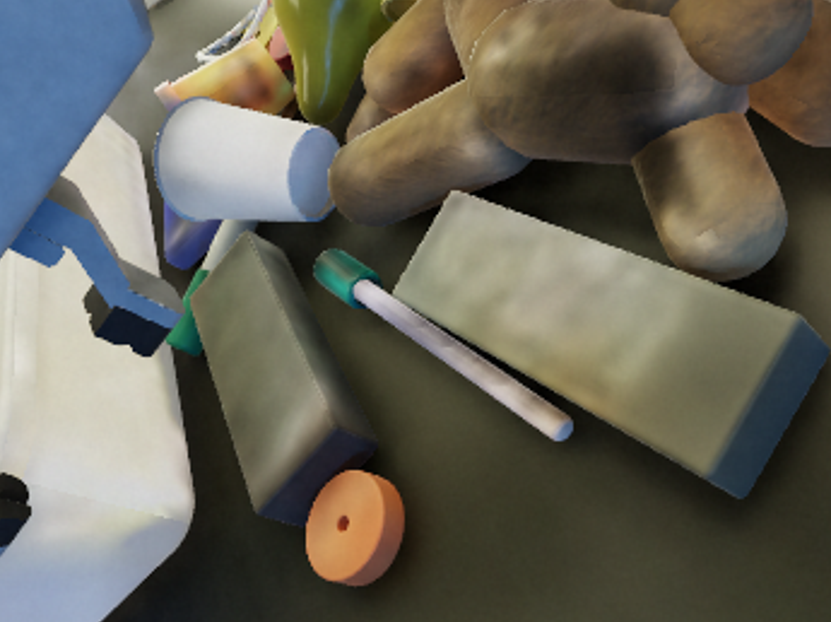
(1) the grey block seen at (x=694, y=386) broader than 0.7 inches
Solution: yes
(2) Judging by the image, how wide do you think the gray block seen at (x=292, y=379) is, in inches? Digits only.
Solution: 1.9
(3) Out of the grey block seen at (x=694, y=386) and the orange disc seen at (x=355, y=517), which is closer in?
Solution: grey block
